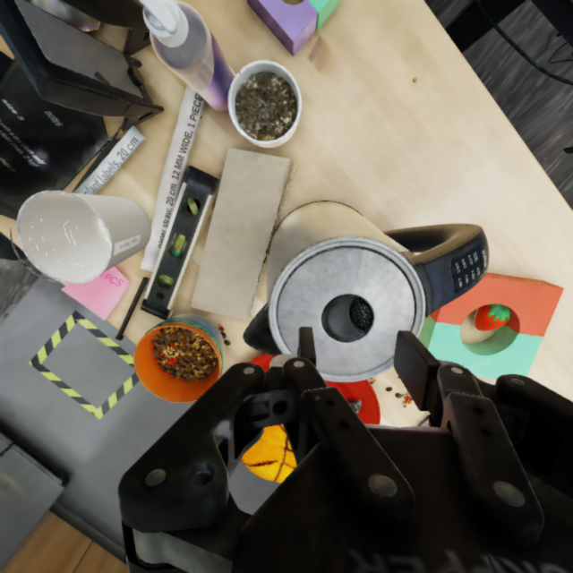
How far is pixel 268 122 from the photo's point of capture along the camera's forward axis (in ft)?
1.18

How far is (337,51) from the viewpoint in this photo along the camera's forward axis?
0.37 meters

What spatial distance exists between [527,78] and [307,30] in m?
1.34

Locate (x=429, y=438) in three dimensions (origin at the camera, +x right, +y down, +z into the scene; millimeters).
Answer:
(39, 42, 85)

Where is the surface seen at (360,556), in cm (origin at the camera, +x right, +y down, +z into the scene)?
(1.3, 4.9, 5.6)

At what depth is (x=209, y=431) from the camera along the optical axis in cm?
8.1

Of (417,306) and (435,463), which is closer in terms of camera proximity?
(435,463)

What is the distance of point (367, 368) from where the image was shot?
24.4 cm

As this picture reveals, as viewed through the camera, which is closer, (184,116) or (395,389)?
(184,116)

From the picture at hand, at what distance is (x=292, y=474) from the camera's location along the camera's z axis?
0.244 ft

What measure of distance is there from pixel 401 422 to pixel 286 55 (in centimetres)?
56.1

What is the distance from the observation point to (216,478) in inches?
2.67

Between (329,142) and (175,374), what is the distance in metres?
0.39

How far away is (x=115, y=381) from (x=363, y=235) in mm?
1877

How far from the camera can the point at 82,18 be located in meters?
0.34

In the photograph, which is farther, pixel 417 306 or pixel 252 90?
pixel 252 90

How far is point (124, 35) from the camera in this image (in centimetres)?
36.8

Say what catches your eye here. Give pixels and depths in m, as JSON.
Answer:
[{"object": "long white strip", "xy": [196, 105], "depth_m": 0.378}, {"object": "flat beige slab", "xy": [236, 287], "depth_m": 0.444}, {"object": "small spirit level", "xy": [194, 211], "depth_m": 0.411}, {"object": "silver kettle", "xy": [337, 275], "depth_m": 0.218}, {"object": "black speaker", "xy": [54, 69], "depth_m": 0.242}, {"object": "small white plant pot", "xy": [273, 93], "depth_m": 0.350}]
